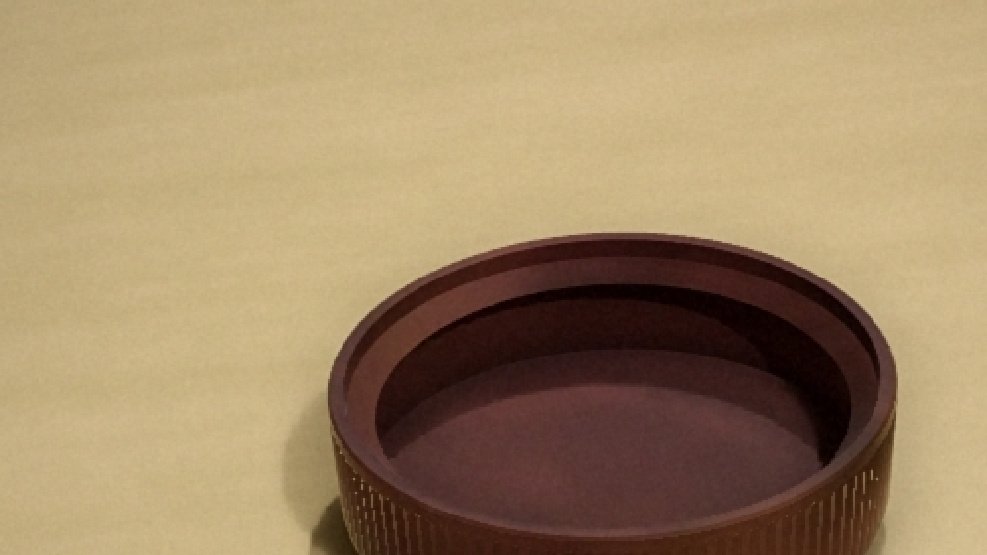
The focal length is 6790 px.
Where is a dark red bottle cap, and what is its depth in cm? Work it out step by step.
Location: (662, 486)
Edge pixels: (331, 443), (894, 443)
Size in the image = 894 − 331 = 563 px
Real size ≈ 4.1 cm
Depth = focal length × real size ÷ size in the image = 6790 × 4.1 ÷ 563 = 49.4 cm
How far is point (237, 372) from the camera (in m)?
0.519
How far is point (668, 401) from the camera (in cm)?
51.0
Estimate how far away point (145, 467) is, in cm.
50.8
